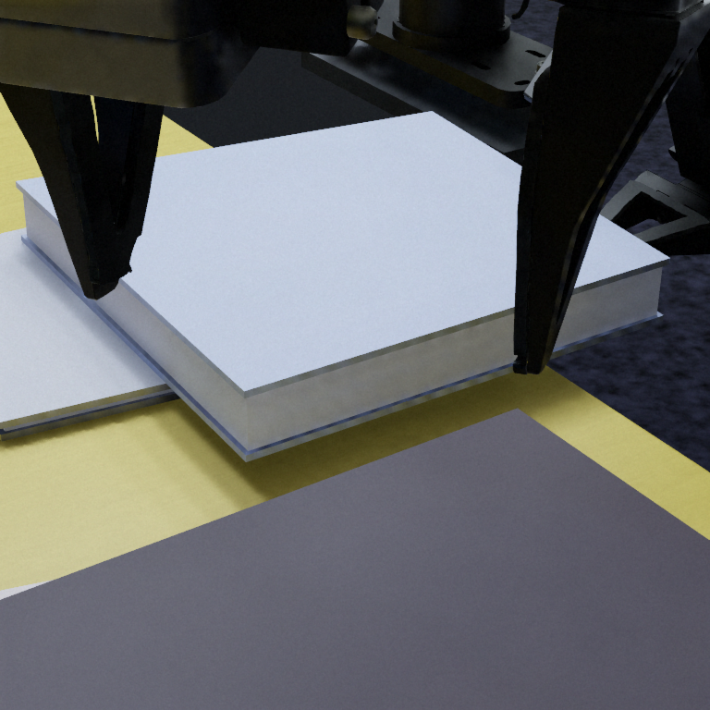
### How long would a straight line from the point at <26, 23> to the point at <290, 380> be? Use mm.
347 millimeters

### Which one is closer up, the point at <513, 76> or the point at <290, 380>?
The point at <290, 380>

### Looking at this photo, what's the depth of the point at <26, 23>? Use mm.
238 millimeters

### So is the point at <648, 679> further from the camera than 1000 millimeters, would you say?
No

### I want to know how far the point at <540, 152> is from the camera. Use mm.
288 millimeters

